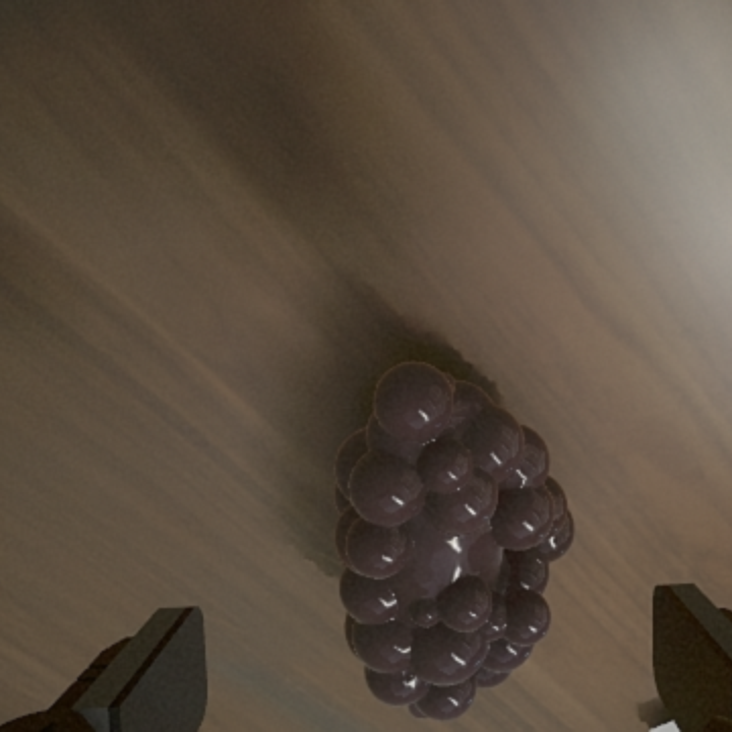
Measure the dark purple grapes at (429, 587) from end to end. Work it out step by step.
True span ≈ 9.8 cm
Endpoints: (397, 707), (483, 392)
Apparent span = sqrt((483 - 397)^2 + (707 - 392)^2) = 327 px
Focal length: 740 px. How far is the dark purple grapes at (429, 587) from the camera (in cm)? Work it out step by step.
Depth = focal length * true span / apparent span = 740 * 9.8 / 327 = 22.2 cm
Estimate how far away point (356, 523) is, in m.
0.200
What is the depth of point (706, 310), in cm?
22.8
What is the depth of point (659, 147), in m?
0.201
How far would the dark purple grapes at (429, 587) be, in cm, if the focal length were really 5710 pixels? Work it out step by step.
Depth = focal length * true span / apparent span = 5710 * 9.8 / 327 = 171.1 cm
